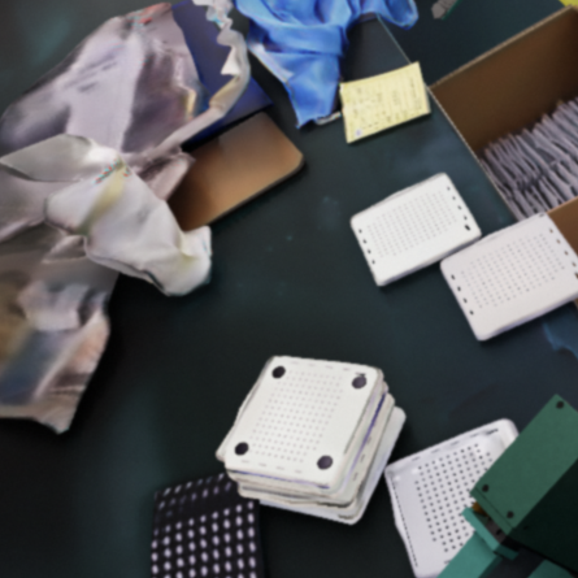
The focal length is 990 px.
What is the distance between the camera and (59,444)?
42.04 inches

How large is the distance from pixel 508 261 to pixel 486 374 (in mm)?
122

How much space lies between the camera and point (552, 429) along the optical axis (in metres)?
0.628

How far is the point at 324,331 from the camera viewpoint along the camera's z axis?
101.8cm

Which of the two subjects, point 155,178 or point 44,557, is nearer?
point 44,557

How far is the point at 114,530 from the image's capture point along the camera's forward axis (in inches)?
37.56

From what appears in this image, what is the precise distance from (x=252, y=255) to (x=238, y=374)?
0.176 meters

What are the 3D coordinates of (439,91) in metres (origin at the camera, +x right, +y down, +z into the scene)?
(0.252, -0.329, 1.671)

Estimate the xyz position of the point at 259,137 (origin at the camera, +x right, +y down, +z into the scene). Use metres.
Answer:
(-0.038, -0.192, 1.273)

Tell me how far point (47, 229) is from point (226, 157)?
9.97 inches

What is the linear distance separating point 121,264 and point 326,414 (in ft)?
1.198

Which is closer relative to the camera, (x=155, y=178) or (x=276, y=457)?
(x=276, y=457)

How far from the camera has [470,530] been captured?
0.777 metres

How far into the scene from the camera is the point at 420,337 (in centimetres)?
96.0

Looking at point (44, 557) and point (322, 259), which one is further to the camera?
point (322, 259)

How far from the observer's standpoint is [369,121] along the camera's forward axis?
3.991 feet

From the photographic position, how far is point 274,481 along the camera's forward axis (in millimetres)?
830
